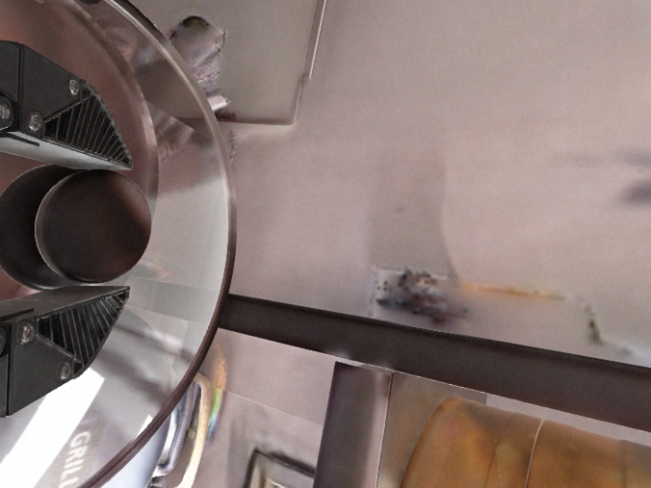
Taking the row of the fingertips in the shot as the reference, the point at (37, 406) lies below it.
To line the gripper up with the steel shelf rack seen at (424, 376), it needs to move 0.141m right.
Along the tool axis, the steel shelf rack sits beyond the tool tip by 0.056m.
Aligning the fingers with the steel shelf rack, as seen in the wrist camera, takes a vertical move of 0.075m down.
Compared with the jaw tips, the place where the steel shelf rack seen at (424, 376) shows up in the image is lower.
